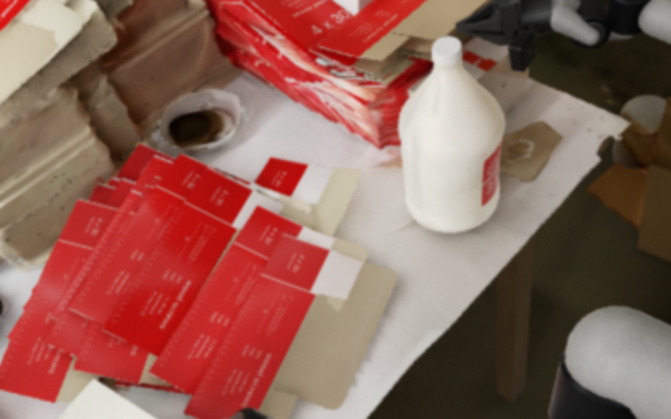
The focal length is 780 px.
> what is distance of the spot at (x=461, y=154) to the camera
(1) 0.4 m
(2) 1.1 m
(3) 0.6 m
2
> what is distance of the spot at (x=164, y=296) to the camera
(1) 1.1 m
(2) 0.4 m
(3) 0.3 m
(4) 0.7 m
1
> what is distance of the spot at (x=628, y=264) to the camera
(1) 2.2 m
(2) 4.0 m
1
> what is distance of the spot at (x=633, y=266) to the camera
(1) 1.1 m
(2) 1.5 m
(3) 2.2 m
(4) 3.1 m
3
